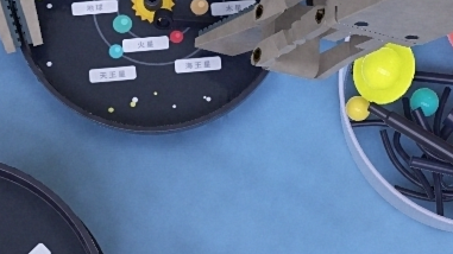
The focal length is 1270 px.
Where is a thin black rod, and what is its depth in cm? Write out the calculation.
Position in the image: (415, 170)
Endpoints: (393, 134), (432, 201)
Span in pixels = √((432 − 393)² + (201 − 134)²) = 78 px
Actual span ≈ 3.5 cm
Depth = focal length × actual span ÷ span in pixels = 1270 × 3.5 ÷ 78 = 57.0 cm
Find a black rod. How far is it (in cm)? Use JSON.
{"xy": [167, 14], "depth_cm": 57.9}
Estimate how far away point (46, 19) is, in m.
0.584
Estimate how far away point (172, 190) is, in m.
0.566
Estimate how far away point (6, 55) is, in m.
0.583
